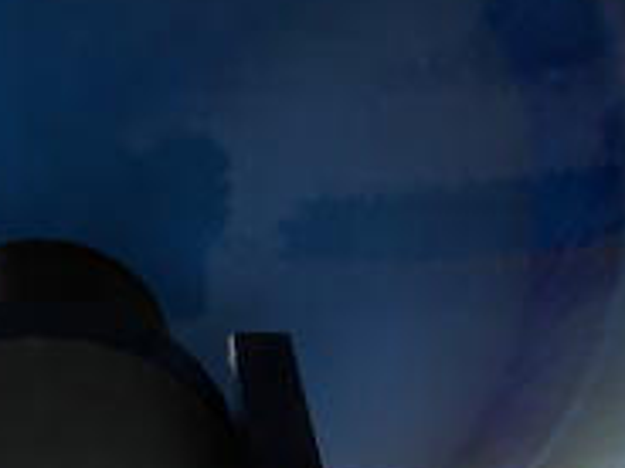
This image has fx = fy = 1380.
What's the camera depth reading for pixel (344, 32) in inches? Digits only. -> 6.8
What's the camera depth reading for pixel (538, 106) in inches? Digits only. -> 7.4
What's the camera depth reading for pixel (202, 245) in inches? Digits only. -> 6.9
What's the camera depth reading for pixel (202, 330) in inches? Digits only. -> 7.1
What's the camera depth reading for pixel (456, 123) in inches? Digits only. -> 7.2
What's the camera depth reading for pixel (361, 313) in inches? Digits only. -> 7.4
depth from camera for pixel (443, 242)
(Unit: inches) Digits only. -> 7.4
